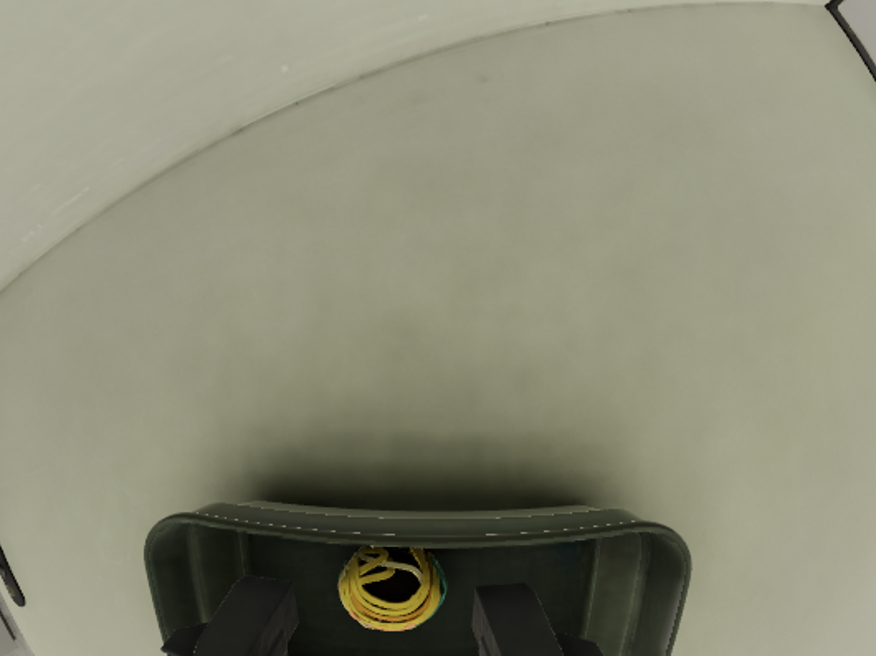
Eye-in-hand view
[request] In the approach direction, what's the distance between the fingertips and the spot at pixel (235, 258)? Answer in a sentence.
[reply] The spot at pixel (235, 258) is 60mm ahead.
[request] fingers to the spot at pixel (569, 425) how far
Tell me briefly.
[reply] Roughly 93mm.
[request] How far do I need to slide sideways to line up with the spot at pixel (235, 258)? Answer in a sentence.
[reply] My estimate is 63mm left.
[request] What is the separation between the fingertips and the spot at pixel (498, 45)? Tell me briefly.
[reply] About 225mm from the spot at pixel (498, 45).
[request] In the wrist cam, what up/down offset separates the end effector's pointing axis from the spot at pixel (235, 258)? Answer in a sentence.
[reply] Shift 110mm up to line up.
